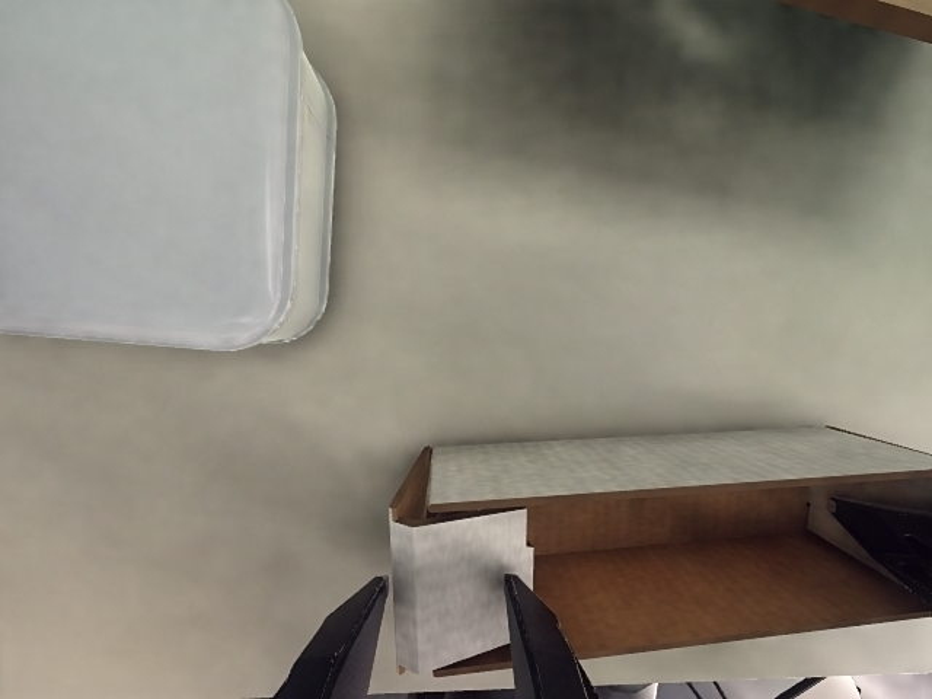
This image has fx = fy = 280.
<question>Which is the closer one to the gripper tips, the surface at (725, 18) or the cardboard box @ (736, 538)?</question>
<answer>cardboard box @ (736, 538)</answer>
<question>quick check: the surface at (312, 143) left or right of the tool tip</question>
<answer>left</answer>
<question>Measure the gap from the fingertips to the surface at (251, 666). [millimetres] Digits only.</question>
<answer>108</answer>
<question>Tell me whether the surface at (312, 143) is above or below the gripper axis in the wrist view, and how far. [millimetres]</question>
<answer>up by 124</answer>
<question>what is distance of the surface at (312, 143) to the camera
[millimetres] Digits only.</question>
<answer>77</answer>
